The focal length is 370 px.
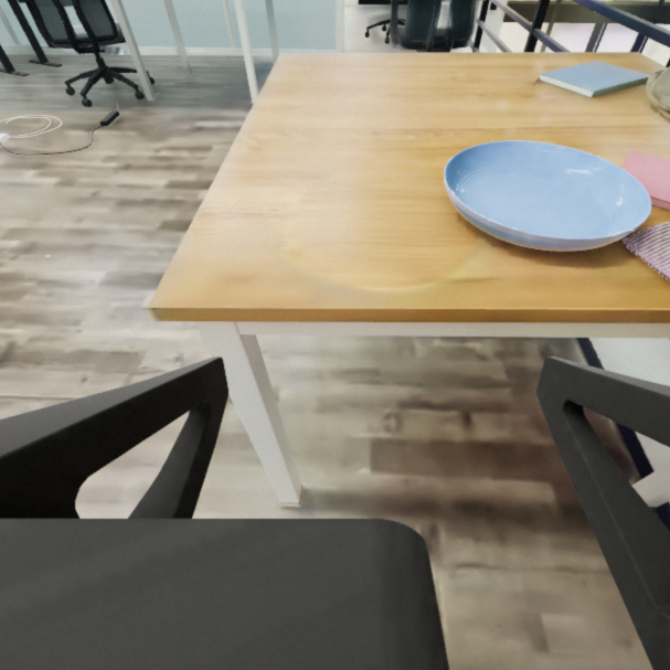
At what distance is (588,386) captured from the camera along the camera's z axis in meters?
0.091

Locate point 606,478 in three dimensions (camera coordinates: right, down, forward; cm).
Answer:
(6.8, 3.5, 9.1)

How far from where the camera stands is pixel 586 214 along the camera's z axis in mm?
472

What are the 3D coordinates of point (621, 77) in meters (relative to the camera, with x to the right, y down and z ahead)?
(0.660, -0.594, 0.800)

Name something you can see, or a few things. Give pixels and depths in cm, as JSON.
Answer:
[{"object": "blue notebook", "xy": [599, 75], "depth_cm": 81.4}, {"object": "light blue plate", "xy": [556, 214], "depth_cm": 47.4}]

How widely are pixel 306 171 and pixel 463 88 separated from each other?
511 mm

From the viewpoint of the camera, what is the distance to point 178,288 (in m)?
0.421

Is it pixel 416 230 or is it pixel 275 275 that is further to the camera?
pixel 416 230

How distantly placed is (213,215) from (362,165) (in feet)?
0.828

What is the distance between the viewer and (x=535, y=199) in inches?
19.68

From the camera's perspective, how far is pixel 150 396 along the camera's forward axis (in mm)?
79

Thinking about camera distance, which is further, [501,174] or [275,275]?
[501,174]

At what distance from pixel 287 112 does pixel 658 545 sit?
2.808 feet

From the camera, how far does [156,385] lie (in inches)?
3.24

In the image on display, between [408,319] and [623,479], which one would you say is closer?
[623,479]

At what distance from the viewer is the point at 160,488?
0.314 ft

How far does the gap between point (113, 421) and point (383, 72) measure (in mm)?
1094

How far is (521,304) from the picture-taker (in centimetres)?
38.3
